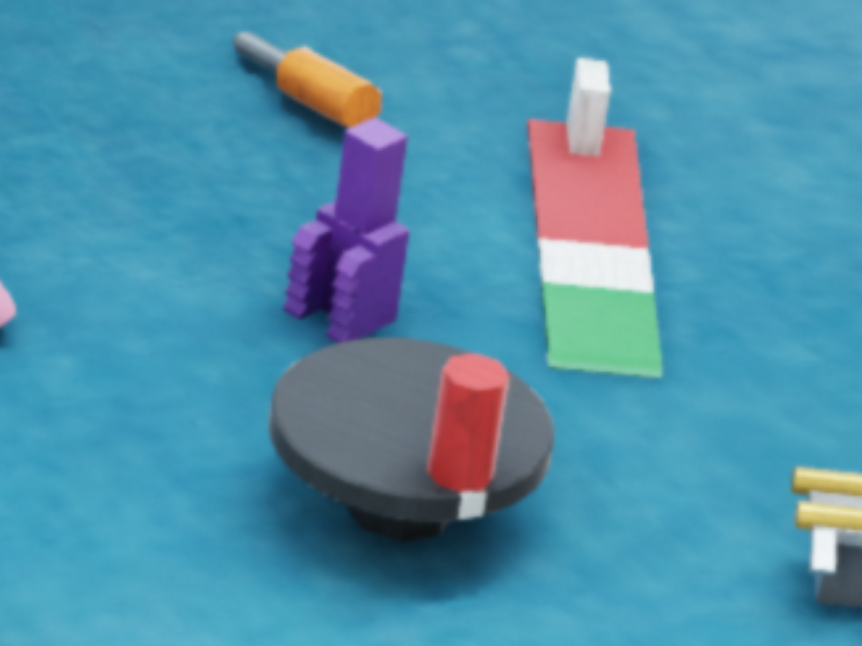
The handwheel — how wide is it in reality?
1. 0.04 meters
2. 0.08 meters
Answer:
2. 0.08 meters
